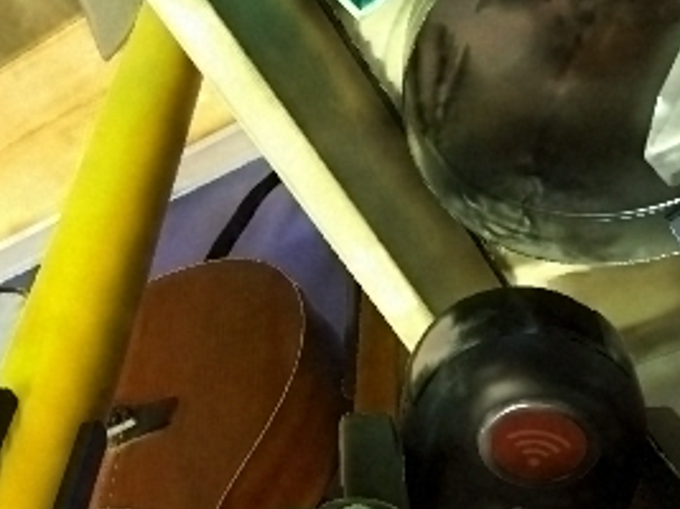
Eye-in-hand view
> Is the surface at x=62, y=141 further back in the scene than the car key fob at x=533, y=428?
Yes
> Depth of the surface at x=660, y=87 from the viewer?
36.3 cm
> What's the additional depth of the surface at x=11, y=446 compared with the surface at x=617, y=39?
17.5 cm
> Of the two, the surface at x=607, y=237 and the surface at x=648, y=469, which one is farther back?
The surface at x=607, y=237
